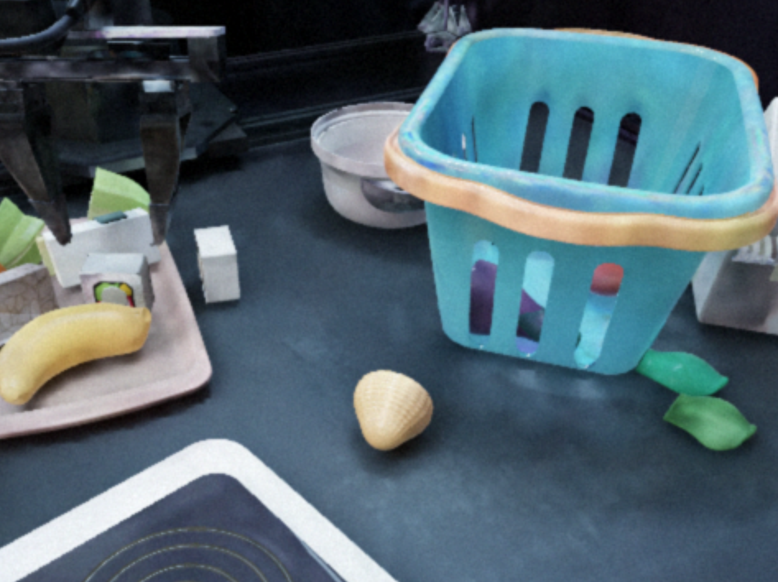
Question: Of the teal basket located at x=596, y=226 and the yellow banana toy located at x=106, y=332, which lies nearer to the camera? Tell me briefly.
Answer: The teal basket is nearer the lens.

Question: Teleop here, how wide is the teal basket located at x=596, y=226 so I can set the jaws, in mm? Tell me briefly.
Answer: 179 millimeters wide.

